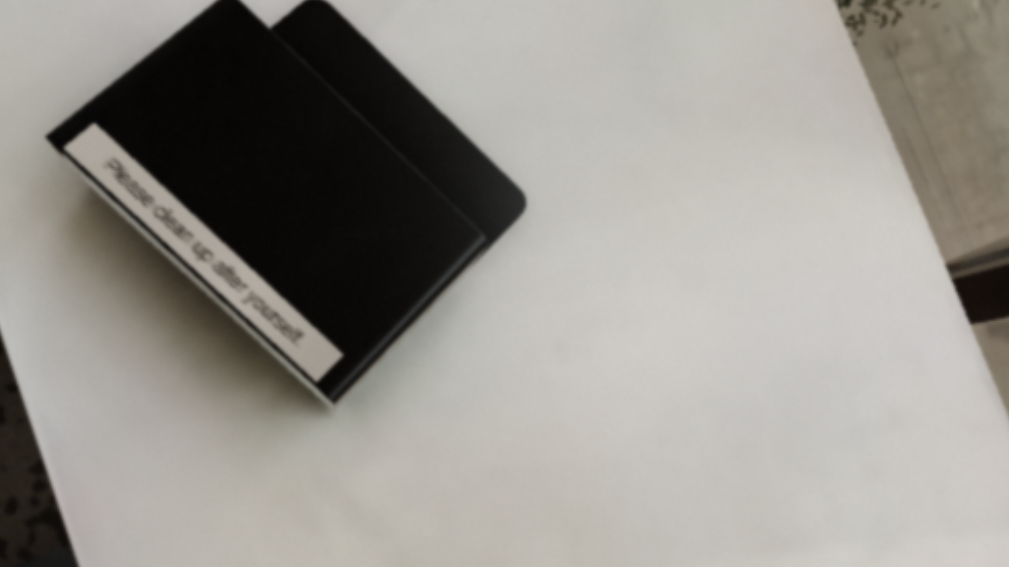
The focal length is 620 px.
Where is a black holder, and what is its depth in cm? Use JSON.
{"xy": [325, 218], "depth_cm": 20.8}
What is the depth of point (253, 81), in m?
0.209
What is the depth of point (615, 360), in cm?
26.5
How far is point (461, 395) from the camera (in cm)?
25.0
